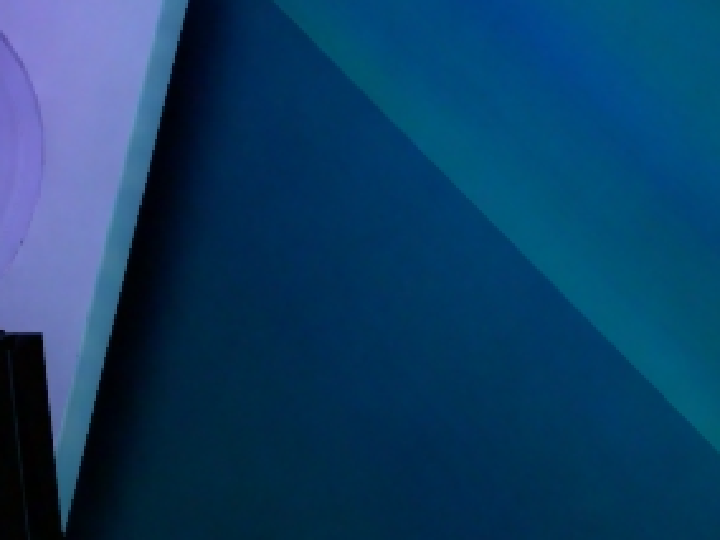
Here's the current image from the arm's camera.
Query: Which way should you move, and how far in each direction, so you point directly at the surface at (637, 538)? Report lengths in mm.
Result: Right by 26 mm; down by 21 mm
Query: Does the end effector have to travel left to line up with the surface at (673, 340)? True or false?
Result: False
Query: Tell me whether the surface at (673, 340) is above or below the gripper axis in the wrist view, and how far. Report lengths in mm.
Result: Up by 3 mm
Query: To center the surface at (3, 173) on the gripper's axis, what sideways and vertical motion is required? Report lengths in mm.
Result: Left by 56 mm; up by 25 mm
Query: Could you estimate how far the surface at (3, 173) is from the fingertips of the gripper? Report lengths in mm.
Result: 75 mm
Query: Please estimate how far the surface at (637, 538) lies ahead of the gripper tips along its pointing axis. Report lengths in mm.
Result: 26 mm
